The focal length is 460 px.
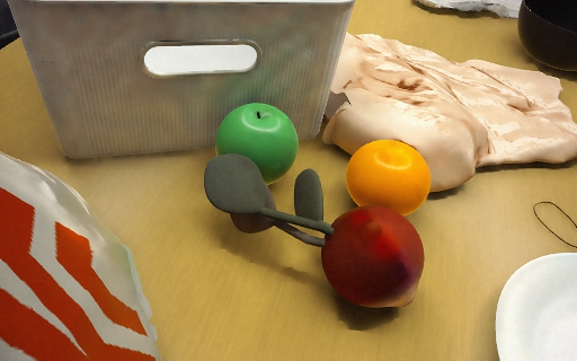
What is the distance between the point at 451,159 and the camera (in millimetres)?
448

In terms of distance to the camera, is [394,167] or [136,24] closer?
[136,24]

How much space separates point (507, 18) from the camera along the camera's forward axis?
85.3 centimetres

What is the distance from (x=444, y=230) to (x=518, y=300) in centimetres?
9.4

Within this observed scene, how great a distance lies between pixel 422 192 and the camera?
40.6 centimetres

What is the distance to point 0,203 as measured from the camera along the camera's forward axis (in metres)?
0.27

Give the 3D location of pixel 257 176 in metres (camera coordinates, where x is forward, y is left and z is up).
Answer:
(0.366, 0.025, 0.003)

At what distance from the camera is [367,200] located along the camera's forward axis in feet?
1.34

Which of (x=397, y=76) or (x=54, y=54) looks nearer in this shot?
(x=54, y=54)

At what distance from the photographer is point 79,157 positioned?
0.45 metres

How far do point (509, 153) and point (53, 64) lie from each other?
0.47 m

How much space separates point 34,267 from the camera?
0.826 feet

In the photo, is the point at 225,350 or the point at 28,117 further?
the point at 28,117

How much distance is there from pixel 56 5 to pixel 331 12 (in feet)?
0.72

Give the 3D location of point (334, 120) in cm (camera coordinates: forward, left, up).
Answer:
(48.4, -4.8, 6.3)

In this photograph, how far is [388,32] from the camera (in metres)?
0.75

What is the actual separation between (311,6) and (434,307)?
10.76 inches
